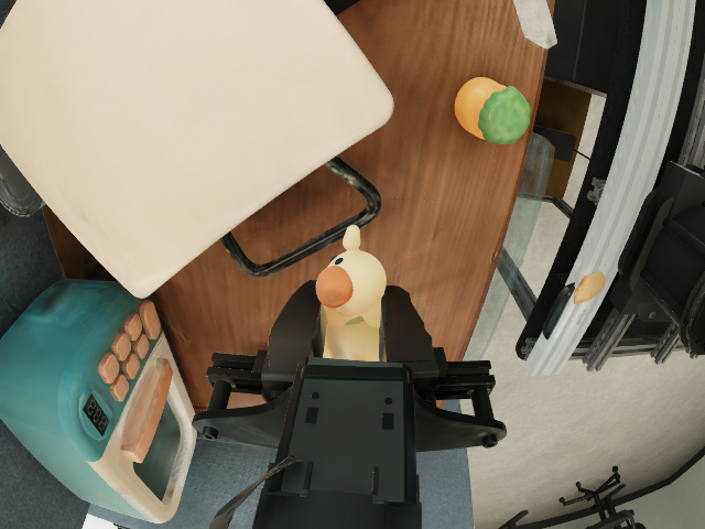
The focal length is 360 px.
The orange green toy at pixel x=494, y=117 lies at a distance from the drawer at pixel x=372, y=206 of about 8.2 centimeters.
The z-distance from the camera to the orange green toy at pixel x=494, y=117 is 16.7 centimeters.
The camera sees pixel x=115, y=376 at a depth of 20.8 centimeters.
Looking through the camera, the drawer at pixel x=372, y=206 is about 19.9 centimeters away.
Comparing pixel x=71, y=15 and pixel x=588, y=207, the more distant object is pixel x=588, y=207.
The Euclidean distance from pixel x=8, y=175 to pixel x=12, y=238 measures 6.8 centimeters.
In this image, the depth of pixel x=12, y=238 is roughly 20.3 centimeters.
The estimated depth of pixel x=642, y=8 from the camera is 16.8 centimeters.
